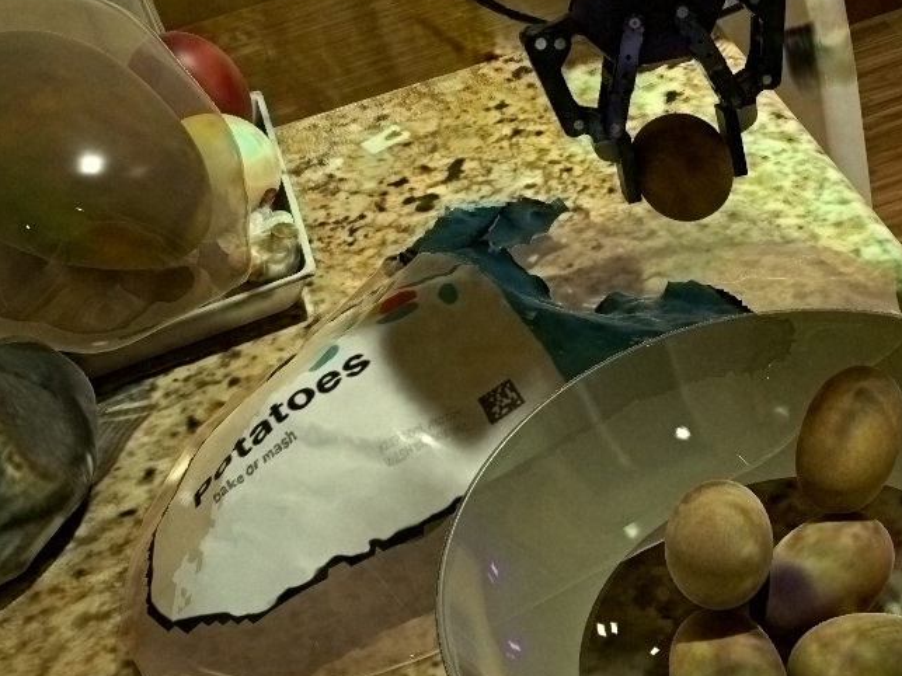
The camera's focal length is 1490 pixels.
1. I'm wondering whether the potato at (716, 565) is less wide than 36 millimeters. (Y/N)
N
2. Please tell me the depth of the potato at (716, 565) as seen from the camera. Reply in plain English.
The potato at (716, 565) sits 647 millimeters from the camera.
